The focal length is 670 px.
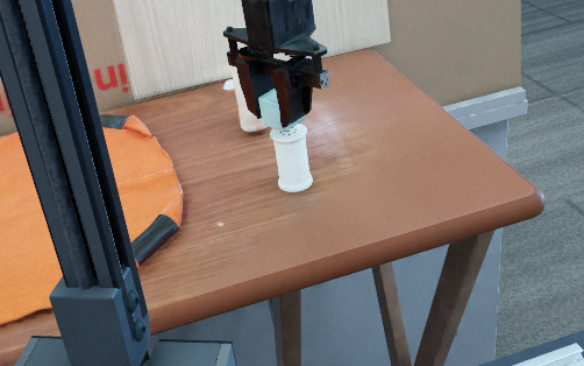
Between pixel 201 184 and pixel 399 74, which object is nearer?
pixel 201 184

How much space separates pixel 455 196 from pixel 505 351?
0.951 m

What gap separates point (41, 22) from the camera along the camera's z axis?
19.1cm

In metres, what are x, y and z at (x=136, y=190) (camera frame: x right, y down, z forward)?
(-0.133, 0.006, 0.572)

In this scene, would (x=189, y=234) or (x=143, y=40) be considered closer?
(x=189, y=234)

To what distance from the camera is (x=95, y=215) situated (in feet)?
0.734

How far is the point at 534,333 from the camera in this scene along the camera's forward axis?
1.386 meters

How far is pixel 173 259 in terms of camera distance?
492 mm

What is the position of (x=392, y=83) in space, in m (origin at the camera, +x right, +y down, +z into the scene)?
(0.104, -0.103, 0.697)

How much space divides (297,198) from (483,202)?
143 mm

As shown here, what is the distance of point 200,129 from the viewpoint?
0.661 m

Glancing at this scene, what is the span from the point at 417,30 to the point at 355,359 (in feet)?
1.712

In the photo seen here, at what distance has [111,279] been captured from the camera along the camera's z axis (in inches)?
9.32

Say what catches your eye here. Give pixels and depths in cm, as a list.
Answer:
- light blue cube (266, 105): 51.0 cm

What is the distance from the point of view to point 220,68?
2.450 ft

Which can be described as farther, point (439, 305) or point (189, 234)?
point (439, 305)

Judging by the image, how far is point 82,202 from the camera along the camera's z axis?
22.1 cm

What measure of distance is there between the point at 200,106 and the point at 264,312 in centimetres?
36.1
